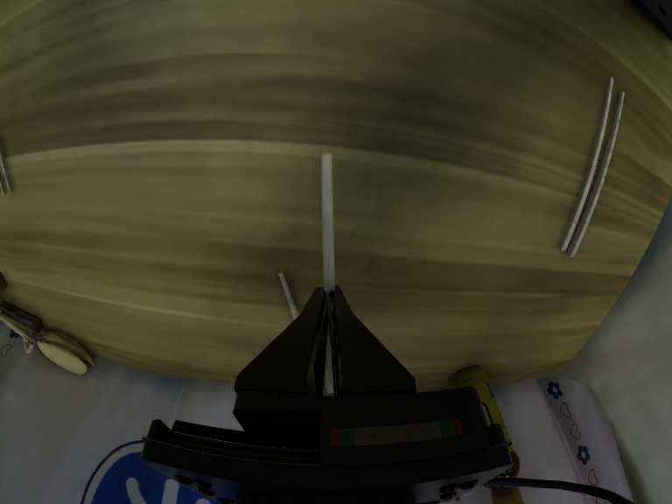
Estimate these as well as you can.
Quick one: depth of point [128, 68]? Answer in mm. About 139mm
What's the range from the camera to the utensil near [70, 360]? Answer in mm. About 269mm
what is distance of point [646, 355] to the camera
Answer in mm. About 219mm
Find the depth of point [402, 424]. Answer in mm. About 65mm
